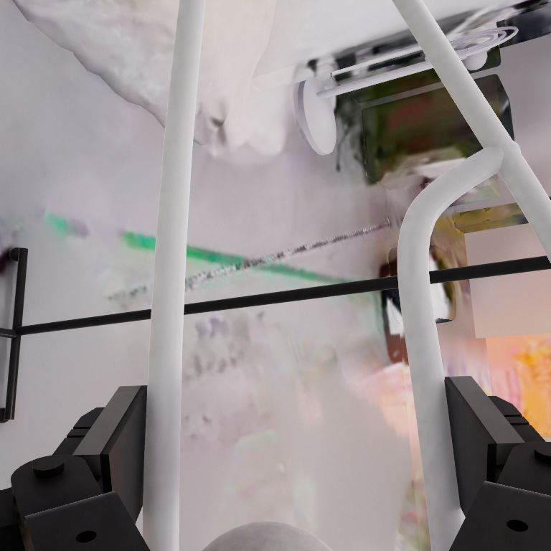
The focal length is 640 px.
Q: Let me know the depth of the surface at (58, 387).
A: about 1.624 meters
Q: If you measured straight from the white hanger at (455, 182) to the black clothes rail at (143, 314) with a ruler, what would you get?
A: about 1.184 meters
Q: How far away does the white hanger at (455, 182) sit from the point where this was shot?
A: about 0.160 meters
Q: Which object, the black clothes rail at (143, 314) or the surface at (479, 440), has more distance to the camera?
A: the black clothes rail at (143, 314)
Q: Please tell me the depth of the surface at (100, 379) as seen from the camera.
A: about 1.755 meters
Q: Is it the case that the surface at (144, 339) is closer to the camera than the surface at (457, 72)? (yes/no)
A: no
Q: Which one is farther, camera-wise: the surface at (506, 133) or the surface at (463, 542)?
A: the surface at (506, 133)
